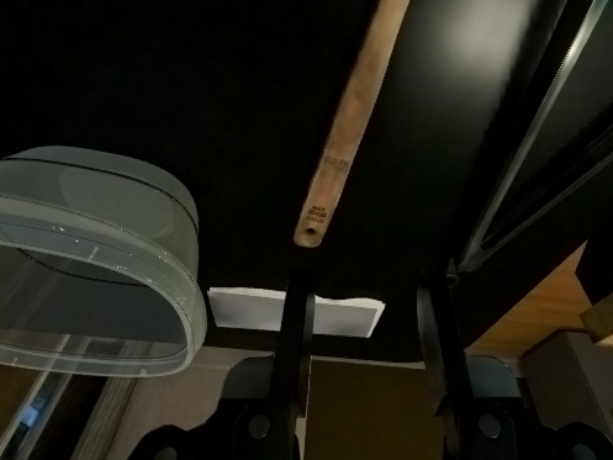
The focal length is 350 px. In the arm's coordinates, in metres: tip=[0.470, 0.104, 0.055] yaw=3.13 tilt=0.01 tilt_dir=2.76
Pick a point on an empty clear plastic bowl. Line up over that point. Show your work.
Empty clear plastic bowl: pixel (67, 253)
Spot straight below the gripper: (361, 119)
Offset right in the picture ≈ -0.121 m
Offset up in the picture ≈ -0.011 m
Picture right, in the arm's axes = (cos(yaw), sin(yaw)) = (cos(3.13), sin(3.13)) = (-1.000, 0.012)
Picture up, in the arm's axes = (-sin(yaw), cos(yaw)) = (-0.012, -1.000)
Move = offset right × picture right + offset up × picture up = -0.121 × (-1.000, 0.012) + (-0.011) × (-0.012, -1.000) = (0.121, 0.010) m
New position = tip + move = (0.470, 0.104) + (0.121, 0.010) = (0.591, 0.114) m
Length of the move = √(0.121² + 0.010²) = 0.121 m
Lined up before the move (within 0.02 m)? 0.121 ≥ 0.02, so no
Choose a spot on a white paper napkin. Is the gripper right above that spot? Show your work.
White paper napkin: pixel (259, 303)
Spot straight below the gripper: (361, 119)
Offset right in the picture ≈ -0.097 m
Offset up in the picture ≈ -0.210 m
Picture right, in the arm's axes = (cos(yaw), sin(yaw)) = (cos(3.13), sin(3.13)) = (-1.000, 0.012)
Picture up, in the arm's axes = (-sin(yaw), cos(yaw)) = (-0.012, -1.000)
Move = offset right × picture right + offset up × picture up = -0.097 × (-1.000, 0.012) + (-0.210) × (-0.012, -1.000) = (0.100, 0.209) m
New position = tip + move = (0.470, 0.104) + (0.100, 0.209) = (0.570, 0.313) m
Length of the move = √(0.100² + 0.209²) = 0.232 m
Lined up (within 0.02 m)? 0.232 ≥ 0.02, so no
